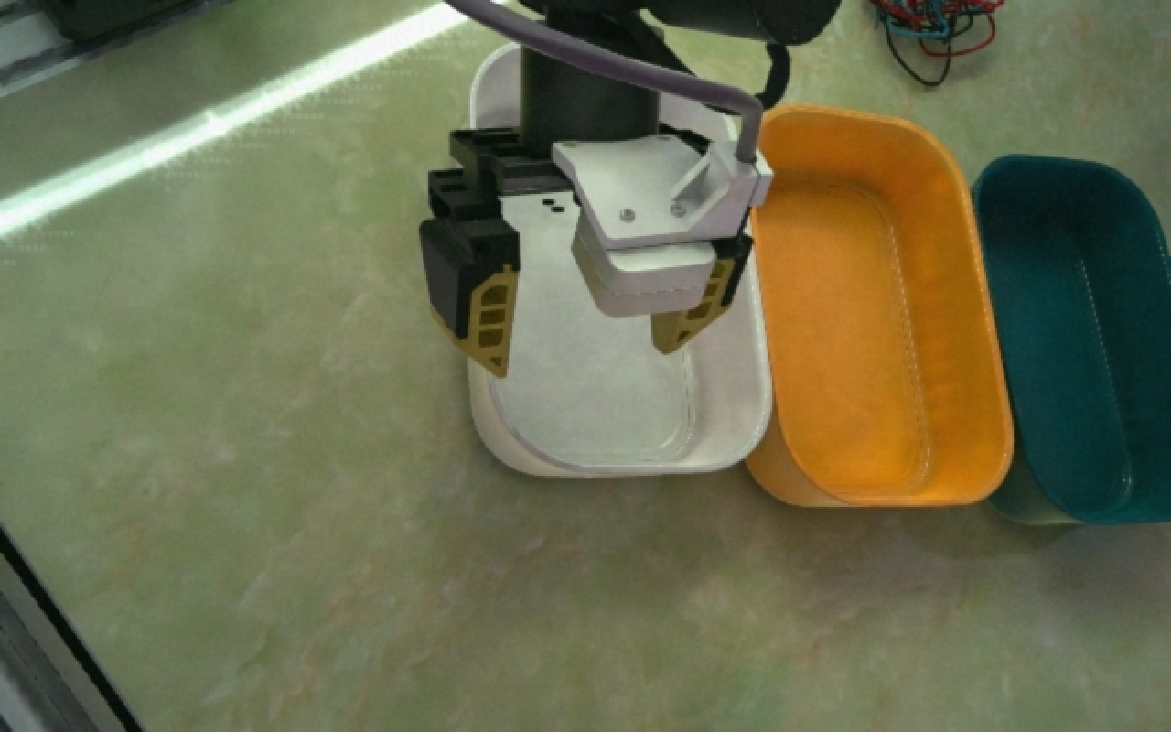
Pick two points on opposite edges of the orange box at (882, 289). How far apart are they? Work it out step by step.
Actual size ≈ 24.5 cm
Edges: (878, 506), (886, 115)
Size in the image = √((886 - 878)² + (506 - 115)²) = 391 px
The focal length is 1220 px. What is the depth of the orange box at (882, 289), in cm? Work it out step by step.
Depth = focal length · actual size / size in the image = 1220 · 24.5 / 391 = 76.4 cm
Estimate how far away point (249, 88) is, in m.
0.670
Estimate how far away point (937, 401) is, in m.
0.775
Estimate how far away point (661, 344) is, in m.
0.552
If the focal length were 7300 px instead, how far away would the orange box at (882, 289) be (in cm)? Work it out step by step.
Depth = focal length · actual size / size in the image = 7300 · 24.5 / 391 = 457.4 cm
